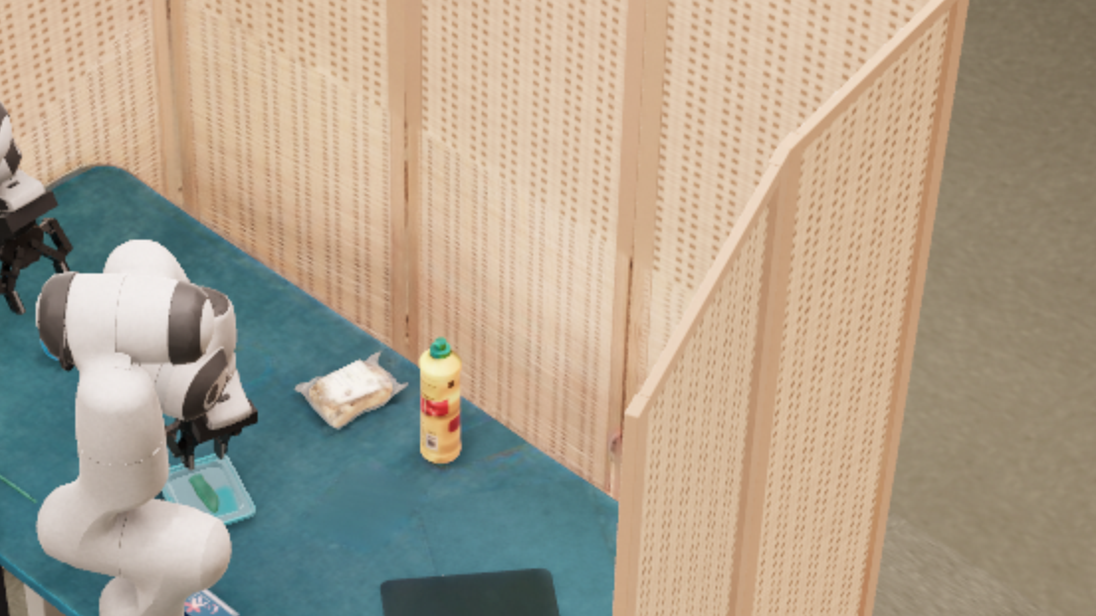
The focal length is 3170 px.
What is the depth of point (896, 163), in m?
4.089
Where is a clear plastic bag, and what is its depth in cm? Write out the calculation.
Location: (369, 389)
Opposite edges: (313, 409), (386, 371)
Span in the image = √((386 - 313)² + (409 - 371)²) = 82 px
Real span ≈ 12.9 cm
Depth = focal length × real span / span in the image = 3170 × 12.9 / 82 = 498.7 cm
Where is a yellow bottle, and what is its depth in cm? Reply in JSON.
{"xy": [442, 414], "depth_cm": 465.0}
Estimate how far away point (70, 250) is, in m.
4.801
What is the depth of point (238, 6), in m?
4.980
